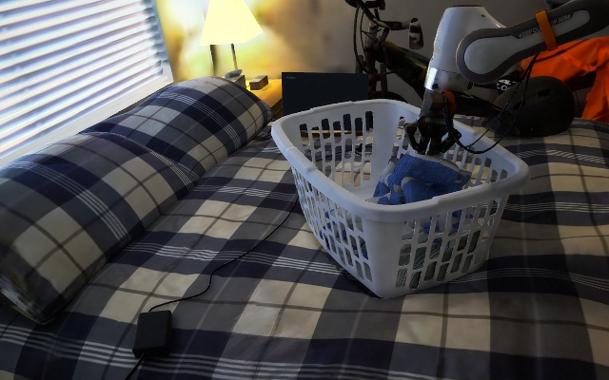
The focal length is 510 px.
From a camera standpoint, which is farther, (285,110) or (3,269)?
(285,110)

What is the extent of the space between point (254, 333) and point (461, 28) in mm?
722

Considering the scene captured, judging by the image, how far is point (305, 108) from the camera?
1.869m

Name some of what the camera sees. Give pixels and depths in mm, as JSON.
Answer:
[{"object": "white laundry basket", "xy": [383, 275], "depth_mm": 1005}, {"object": "plaid pillow", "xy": [77, 199], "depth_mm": 1264}, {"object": "bike", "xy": [409, 64], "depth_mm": 2341}, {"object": "bedside lamp", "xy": [236, 21], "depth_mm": 2479}]

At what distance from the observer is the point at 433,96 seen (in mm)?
1023

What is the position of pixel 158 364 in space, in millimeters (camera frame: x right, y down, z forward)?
(-275, 329, 962)

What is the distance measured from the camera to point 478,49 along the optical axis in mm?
921

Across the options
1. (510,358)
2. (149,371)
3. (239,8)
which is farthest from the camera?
(239,8)

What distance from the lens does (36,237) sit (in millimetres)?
1133

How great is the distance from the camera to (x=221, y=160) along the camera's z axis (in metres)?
1.744

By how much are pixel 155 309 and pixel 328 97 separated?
1.072 meters

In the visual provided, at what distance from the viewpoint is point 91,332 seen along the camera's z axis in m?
1.053

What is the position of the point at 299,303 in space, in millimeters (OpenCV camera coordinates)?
(-11, 230, 1034)

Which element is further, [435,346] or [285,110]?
[285,110]

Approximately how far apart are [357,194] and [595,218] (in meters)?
0.598

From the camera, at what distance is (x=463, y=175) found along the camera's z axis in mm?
1116

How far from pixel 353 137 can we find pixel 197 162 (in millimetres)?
540

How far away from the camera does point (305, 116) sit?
135.5 cm
